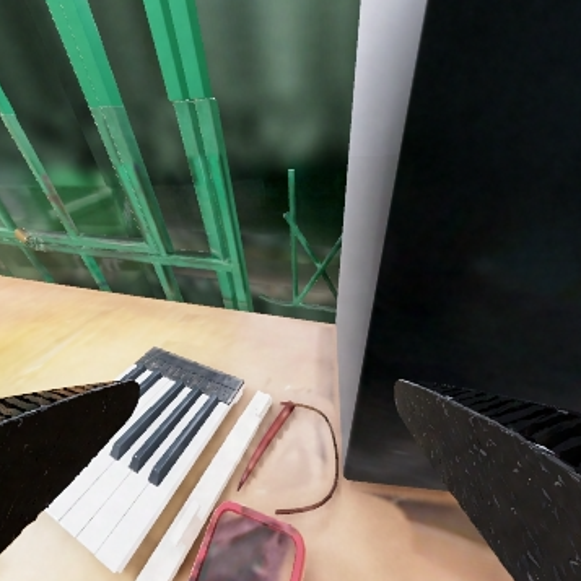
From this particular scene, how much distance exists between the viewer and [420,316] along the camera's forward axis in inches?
5.11

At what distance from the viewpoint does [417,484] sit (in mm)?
254

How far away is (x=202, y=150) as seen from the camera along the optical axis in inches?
15.49

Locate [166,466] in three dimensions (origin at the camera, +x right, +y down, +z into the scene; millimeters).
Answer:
(-119, 163, 256)

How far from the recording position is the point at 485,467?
0.182 feet

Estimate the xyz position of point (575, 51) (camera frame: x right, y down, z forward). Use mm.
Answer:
(82, -70, 64)

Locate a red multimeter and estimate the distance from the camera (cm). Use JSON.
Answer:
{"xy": [256, 563], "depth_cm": 19.8}

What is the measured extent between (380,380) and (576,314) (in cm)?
10.1

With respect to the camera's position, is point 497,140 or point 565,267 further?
point 565,267

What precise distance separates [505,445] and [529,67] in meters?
0.102

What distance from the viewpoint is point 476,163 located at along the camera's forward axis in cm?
8.4

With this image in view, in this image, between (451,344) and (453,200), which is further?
(451,344)

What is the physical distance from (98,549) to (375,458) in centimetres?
23.1

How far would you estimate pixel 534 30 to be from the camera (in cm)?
6.2

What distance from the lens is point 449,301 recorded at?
12.2 centimetres

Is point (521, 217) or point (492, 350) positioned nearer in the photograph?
point (521, 217)

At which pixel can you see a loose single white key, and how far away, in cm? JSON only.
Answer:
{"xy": [228, 454], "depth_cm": 28.3}

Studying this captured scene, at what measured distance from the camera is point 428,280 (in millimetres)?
116

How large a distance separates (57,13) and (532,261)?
61.7 centimetres

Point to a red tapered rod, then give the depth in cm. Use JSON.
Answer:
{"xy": [274, 427], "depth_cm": 30.1}
